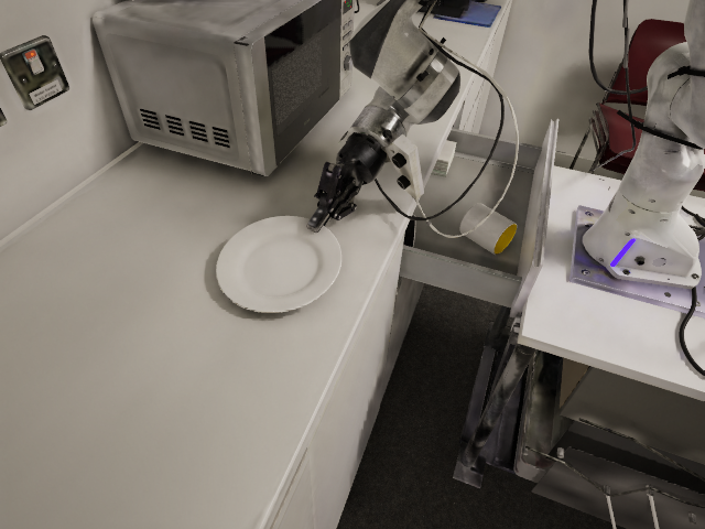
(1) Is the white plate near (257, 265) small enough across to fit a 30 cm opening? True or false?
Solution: True
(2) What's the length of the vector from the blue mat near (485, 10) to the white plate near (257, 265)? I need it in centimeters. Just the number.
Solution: 146.7
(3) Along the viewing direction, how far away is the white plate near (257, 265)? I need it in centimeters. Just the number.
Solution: 70.8
